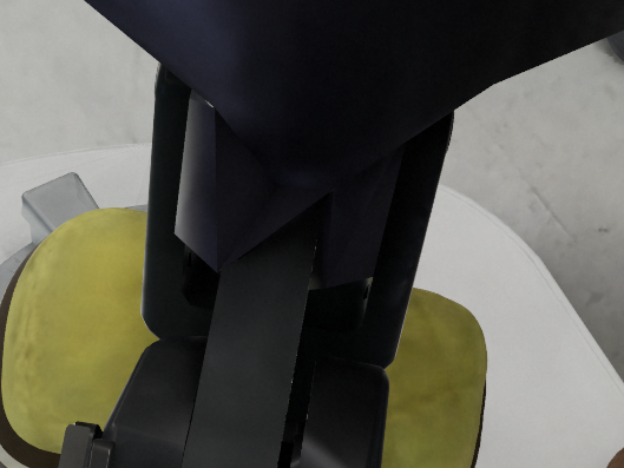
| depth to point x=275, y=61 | 115 millimeters |
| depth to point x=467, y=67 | 116 millimeters |
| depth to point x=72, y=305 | 213 millimeters |
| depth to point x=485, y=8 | 111 millimeters |
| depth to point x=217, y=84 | 120 millimeters |
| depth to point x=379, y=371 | 134 millimeters |
